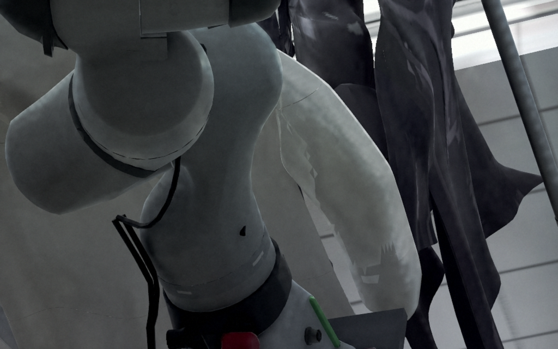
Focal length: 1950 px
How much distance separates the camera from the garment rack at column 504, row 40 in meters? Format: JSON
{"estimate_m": 2.42}

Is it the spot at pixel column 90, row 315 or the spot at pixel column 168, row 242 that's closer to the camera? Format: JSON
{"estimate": "spot at pixel column 168, row 242"}

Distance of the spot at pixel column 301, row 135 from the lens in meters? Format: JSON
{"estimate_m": 2.07}

